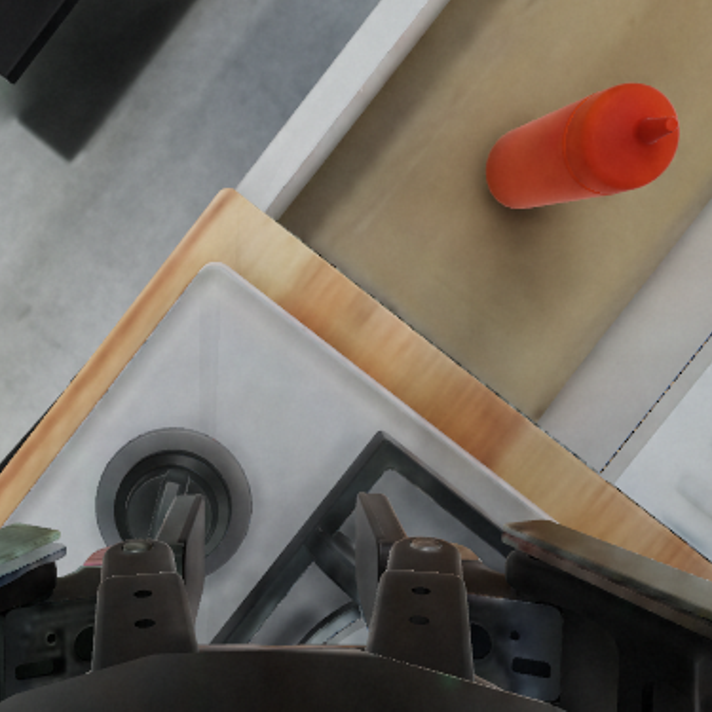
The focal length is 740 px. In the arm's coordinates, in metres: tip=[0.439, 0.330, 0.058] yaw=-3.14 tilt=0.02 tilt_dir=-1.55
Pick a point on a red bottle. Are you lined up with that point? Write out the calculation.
Red bottle: pixel (576, 152)
Going straight down, the gripper lands at: (281, 475)
Offset right in the picture ≈ 0.094 m
Offset up in the picture ≈ 0.101 m
Picture right, in the arm's axes = (cos(yaw), sin(yaw)) = (cos(-3.14), sin(-3.14)) = (-1.000, -0.002)
Picture up, in the arm's axes = (-sin(yaw), cos(yaw)) = (0.002, -1.000)
Move = offset right * picture right + offset up * picture up = 0.094 * (-1.000, -0.002) + 0.101 * (0.002, -1.000) = (-0.094, -0.101) m
New position = tip + move = (0.439, 0.330) + (-0.094, -0.101) = (0.345, 0.229) m
Distance to move = sqrt((-0.094)^2 + (-0.101)^2) = 0.138 m
Lined up (within 0.02 m)? 0.138 >= 0.02, so no
